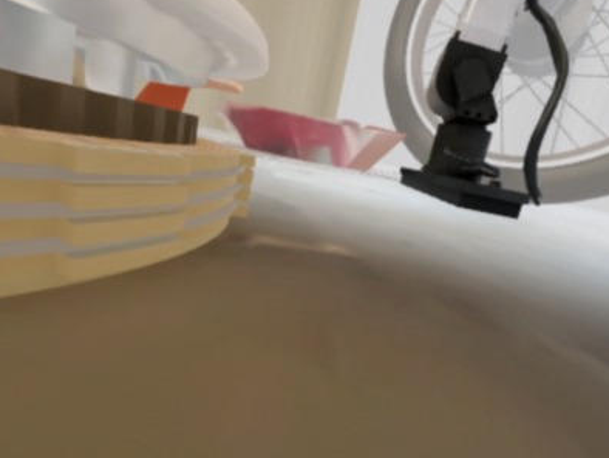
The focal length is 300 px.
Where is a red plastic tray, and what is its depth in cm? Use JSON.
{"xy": [300, 136], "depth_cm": 47.5}
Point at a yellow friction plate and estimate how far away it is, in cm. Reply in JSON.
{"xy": [173, 192], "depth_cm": 4.7}
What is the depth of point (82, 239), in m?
0.04
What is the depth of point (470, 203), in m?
0.28
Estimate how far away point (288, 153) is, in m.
0.50
